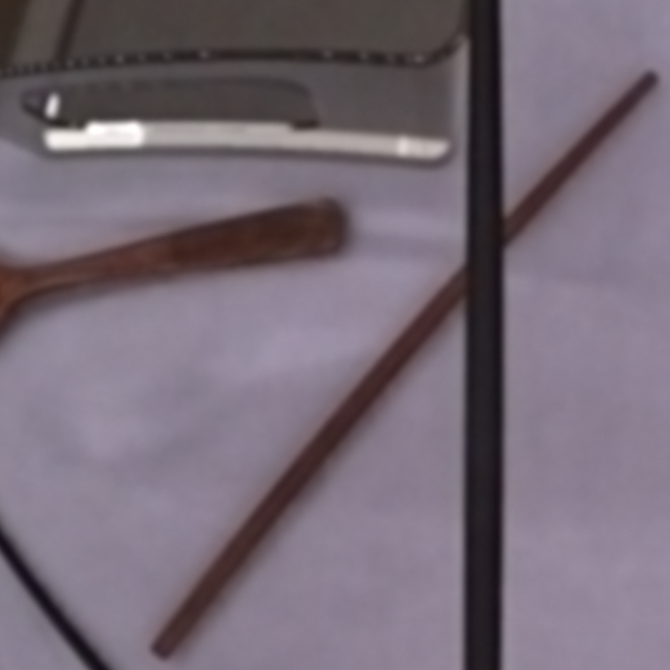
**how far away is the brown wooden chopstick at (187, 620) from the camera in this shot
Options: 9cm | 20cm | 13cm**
20cm

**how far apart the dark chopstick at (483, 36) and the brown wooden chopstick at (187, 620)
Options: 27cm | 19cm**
19cm

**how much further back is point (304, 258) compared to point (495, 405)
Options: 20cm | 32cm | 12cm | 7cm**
12cm

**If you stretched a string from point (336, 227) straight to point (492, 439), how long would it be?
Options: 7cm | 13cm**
13cm

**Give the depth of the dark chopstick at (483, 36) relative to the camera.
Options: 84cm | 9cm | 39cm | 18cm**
9cm

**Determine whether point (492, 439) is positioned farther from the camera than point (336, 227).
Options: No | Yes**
No

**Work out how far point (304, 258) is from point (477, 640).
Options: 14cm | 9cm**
14cm

